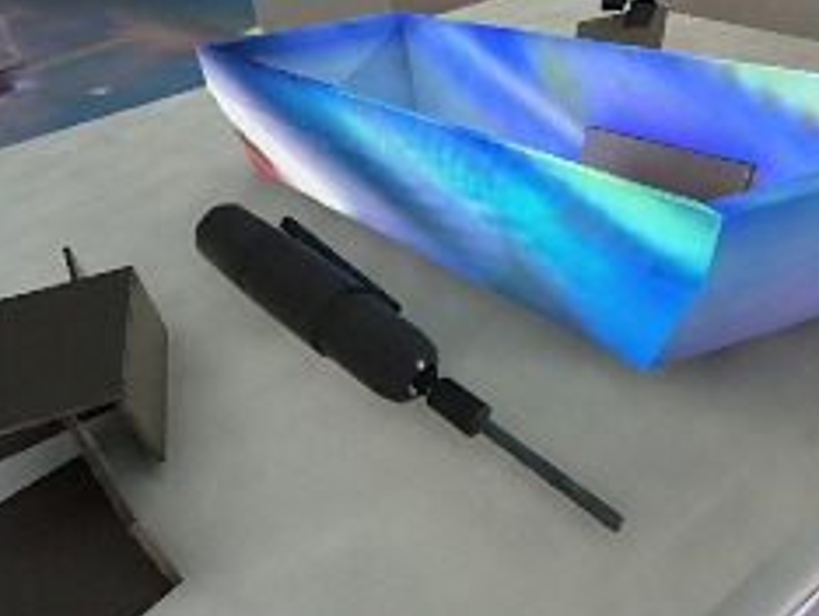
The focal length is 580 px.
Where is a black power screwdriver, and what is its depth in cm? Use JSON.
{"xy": [341, 313], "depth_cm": 22.9}
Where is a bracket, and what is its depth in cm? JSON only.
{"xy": [26, 610], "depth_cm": 18.2}
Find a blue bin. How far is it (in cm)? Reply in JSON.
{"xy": [687, 274], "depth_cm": 18.5}
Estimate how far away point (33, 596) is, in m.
0.186
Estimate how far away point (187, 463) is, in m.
0.219
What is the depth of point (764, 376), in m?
0.221
